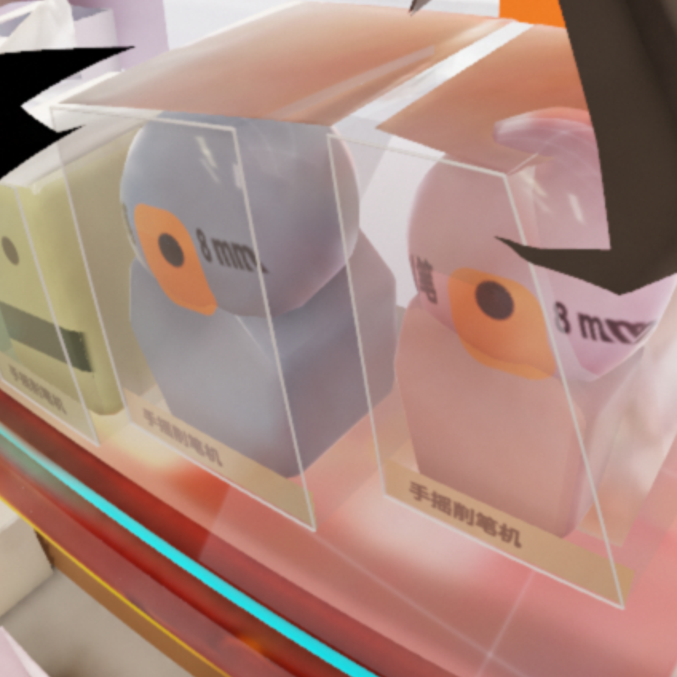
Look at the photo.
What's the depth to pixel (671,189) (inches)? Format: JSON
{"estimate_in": 0.7}
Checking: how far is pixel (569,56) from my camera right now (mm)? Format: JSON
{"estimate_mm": 225}
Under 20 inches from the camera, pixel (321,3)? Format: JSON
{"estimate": true}
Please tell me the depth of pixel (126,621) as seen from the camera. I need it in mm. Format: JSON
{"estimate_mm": 530}
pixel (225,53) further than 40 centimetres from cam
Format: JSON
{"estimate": false}
